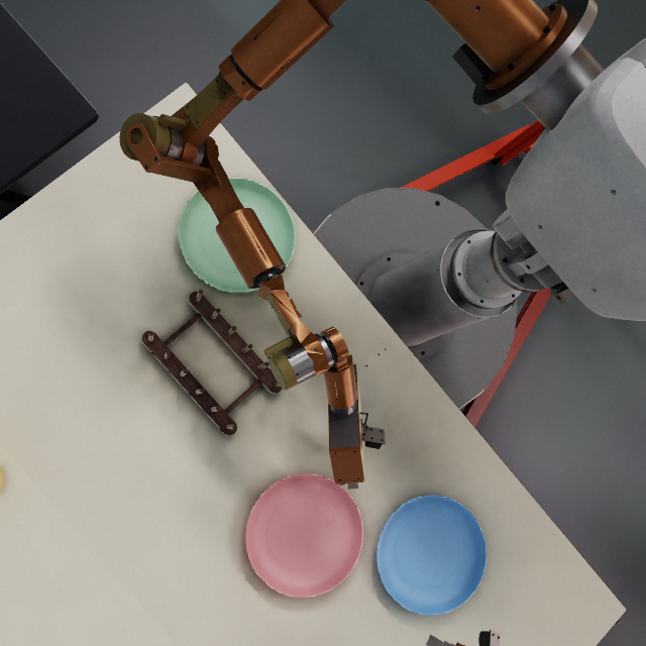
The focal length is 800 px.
Is the wooden dish rack near (251, 360) in excess of 0.9 metres from the lens?
[A] No
[B] Yes
Answer:
B
By what amount is the spot at (432, 45) deeper than the blue plate near (424, 535)?
[A] 1.85 metres
[B] 0.97 metres
[C] 3.51 metres
Answer:
B
depth from camera for the spot at (549, 375)
[A] 2.28 metres
[B] 4.89 metres
Answer:
A
I want to know how far the pink plate near (305, 524) is from the camera.
[A] 2.51 metres
[B] 1.31 metres
[C] 4.81 metres
[D] 0.68 metres
Answer:
B
Estimate how far from the lens the spot at (487, 137) is.
[A] 2.32 metres
[B] 4.61 metres
Answer:
A
